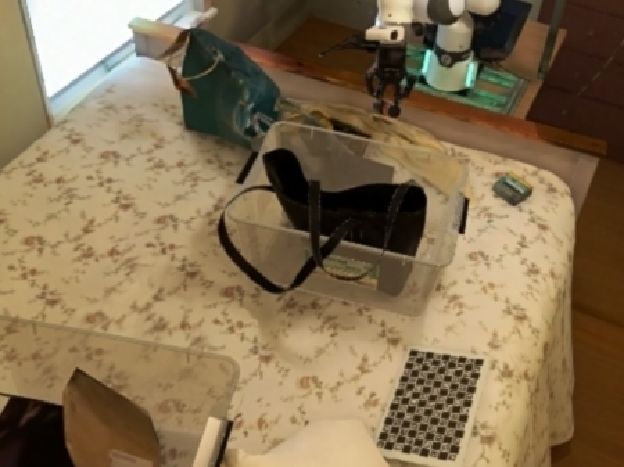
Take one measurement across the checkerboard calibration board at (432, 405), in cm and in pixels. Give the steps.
Physical span ≈ 20.1 cm
Endpoints: (391, 394), (475, 417)
Span in the image = √((475 - 391)² + (417 - 394)²) = 87 px
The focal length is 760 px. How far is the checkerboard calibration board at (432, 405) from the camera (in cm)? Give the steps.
Depth = focal length × physical span / span in the image = 760 × 20.1 / 87 = 175.6 cm
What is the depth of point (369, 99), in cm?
245.5
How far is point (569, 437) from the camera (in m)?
2.448
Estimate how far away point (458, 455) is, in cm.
159.1
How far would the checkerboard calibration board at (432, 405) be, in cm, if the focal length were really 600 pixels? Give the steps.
Depth = focal length × physical span / span in the image = 600 × 20.1 / 87 = 138.6 cm
